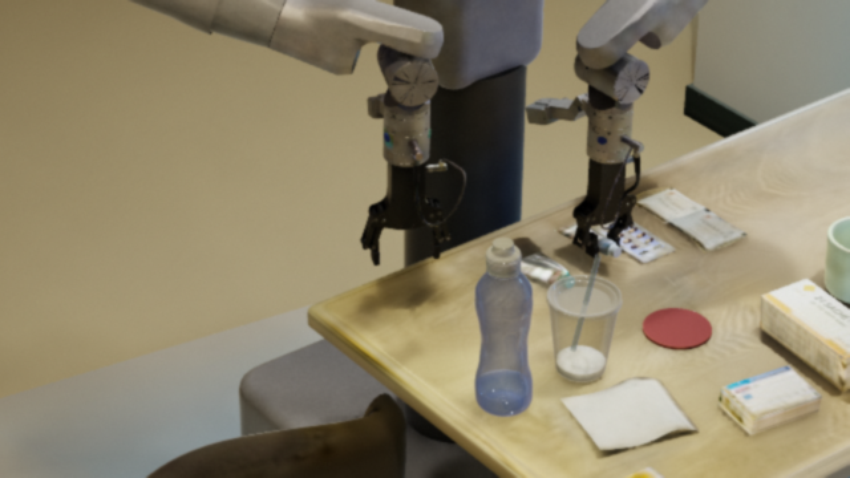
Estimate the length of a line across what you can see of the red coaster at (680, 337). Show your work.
Physical size ≈ 8.8 cm
Opposite edges: (642, 329), (711, 329)
Size in pixels = 711 - 642 = 69 px
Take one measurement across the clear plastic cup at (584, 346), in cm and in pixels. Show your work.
Physical size ≈ 7.0 cm
Opposite edges: (552, 345), (609, 348)
Size in pixels = sqrt((609 - 552)^2 + (348 - 345)^2) = 57 px
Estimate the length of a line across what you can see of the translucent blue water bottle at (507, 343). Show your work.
Physical size ≈ 5.5 cm
Opposite edges: (480, 343), (527, 343)
Size in pixels = 527 - 480 = 47 px
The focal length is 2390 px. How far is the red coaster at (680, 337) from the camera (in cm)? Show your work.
Distance = focal length * physical size / size in pixels = 2390 * 8.8 / 69 = 304.8 cm
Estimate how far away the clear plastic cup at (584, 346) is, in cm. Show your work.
Distance = focal length * physical size / size in pixels = 2390 * 7.0 / 57 = 293.5 cm
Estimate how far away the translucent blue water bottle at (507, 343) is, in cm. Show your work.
Distance = focal length * physical size / size in pixels = 2390 * 5.5 / 47 = 279.7 cm
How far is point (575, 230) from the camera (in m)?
3.19
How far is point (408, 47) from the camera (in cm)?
280.9
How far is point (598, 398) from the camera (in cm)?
291.6
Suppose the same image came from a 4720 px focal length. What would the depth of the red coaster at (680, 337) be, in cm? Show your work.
Distance = focal length * physical size / size in pixels = 4720 * 8.8 / 69 = 602.0 cm
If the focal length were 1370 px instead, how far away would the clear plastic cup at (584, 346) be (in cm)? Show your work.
Distance = focal length * physical size / size in pixels = 1370 * 7.0 / 57 = 168.2 cm
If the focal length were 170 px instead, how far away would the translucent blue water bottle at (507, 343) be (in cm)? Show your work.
Distance = focal length * physical size / size in pixels = 170 * 5.5 / 47 = 19.9 cm
